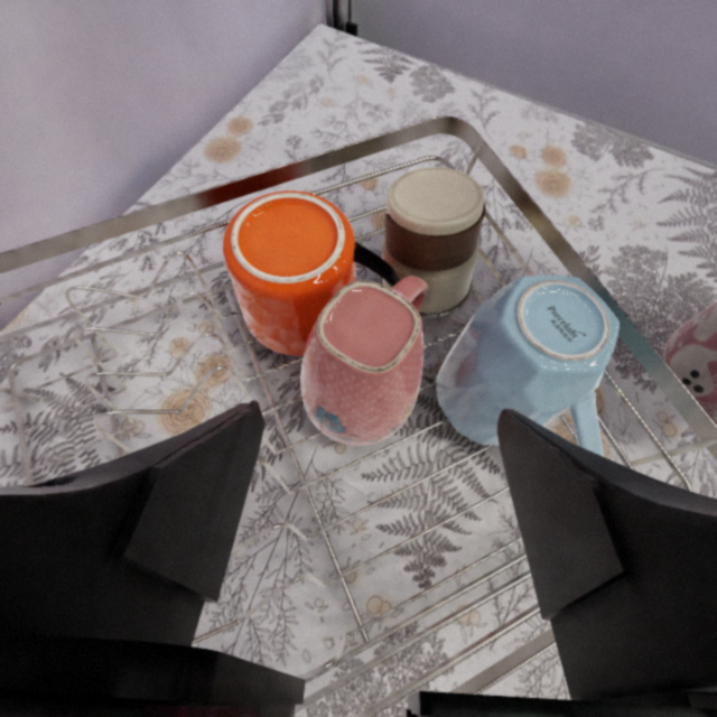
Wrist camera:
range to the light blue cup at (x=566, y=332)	204 mm
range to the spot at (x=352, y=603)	251 mm
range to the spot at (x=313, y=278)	240 mm
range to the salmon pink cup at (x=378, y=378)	200 mm
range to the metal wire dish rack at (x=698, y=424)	219 mm
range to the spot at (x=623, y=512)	75 mm
